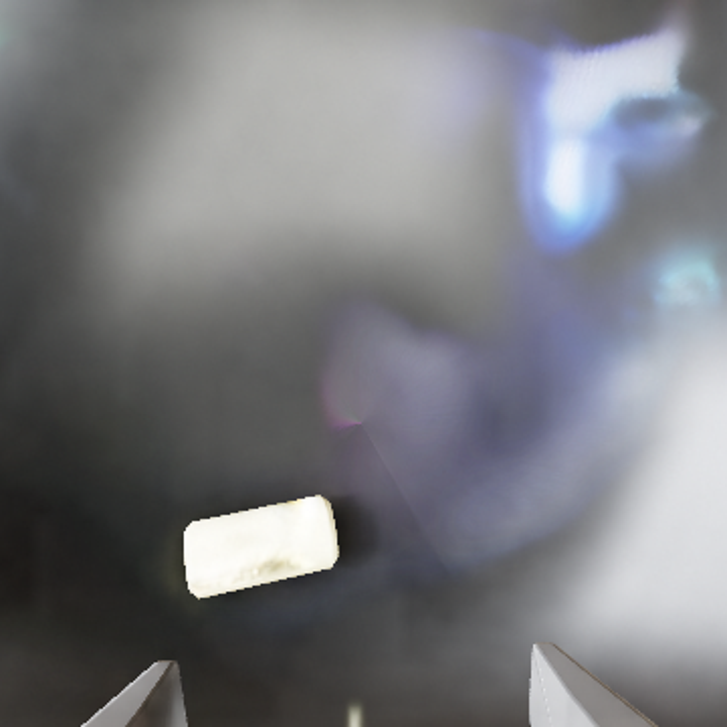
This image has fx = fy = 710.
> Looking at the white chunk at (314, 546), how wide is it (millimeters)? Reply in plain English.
About 19 mm across.
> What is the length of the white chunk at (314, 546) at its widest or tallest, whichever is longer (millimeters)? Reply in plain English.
Around 40 mm, longest side.
